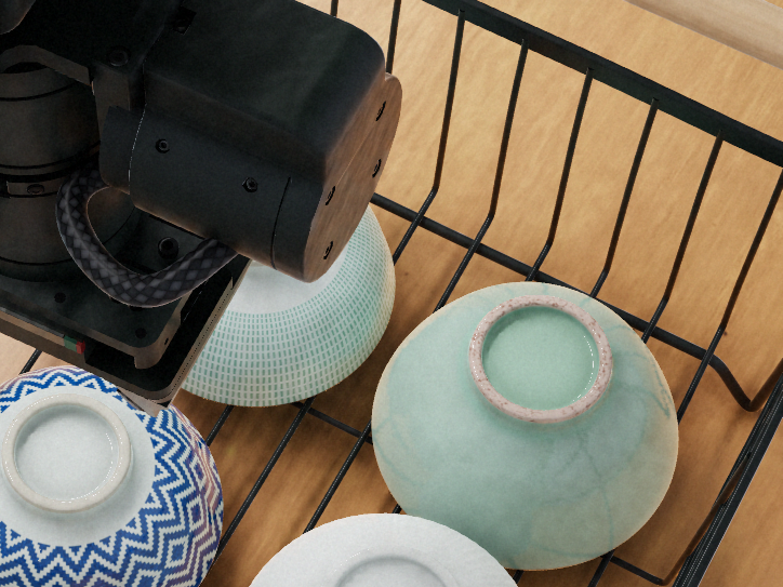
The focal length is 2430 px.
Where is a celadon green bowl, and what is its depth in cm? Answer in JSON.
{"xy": [561, 462], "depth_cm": 89.3}
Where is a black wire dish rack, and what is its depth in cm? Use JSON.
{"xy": [627, 81], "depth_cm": 87.8}
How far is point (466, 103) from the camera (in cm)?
105.7
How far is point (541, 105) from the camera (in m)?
1.056
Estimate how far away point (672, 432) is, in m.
0.931
